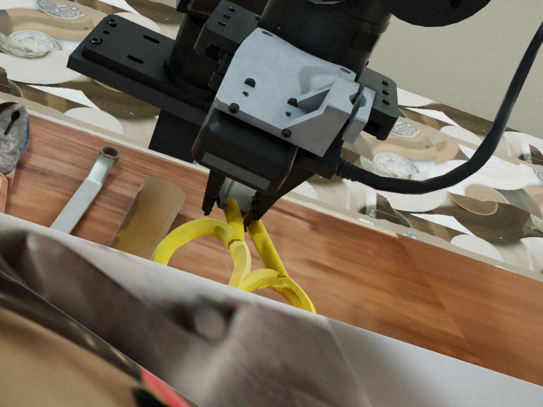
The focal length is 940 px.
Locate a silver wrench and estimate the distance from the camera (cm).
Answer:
(81,205), 64.1 cm

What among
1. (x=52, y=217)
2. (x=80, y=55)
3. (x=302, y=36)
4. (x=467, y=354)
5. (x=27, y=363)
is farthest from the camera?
(x=80, y=55)

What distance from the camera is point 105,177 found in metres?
0.67

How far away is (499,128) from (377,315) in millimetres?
248

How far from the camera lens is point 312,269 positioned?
2.245 feet

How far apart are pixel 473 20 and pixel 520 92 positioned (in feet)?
0.98

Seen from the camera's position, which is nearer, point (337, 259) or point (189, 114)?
point (337, 259)

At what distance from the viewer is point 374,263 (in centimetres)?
71.4

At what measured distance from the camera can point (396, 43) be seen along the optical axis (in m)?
2.10

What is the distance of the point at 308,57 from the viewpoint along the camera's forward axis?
433mm

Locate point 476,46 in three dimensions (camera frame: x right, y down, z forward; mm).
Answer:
(482, -370, 2224)

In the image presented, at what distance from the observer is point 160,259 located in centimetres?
43.6

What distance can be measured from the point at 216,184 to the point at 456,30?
1.88 meters

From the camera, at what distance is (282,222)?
713mm

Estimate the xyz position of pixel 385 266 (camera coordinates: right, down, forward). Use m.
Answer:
(0.086, 0.048, 0.716)

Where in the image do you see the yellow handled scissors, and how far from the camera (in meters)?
(244,280), 0.449 meters

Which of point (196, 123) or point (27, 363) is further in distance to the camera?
point (196, 123)

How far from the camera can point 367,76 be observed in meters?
0.48

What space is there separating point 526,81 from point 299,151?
1.88 metres
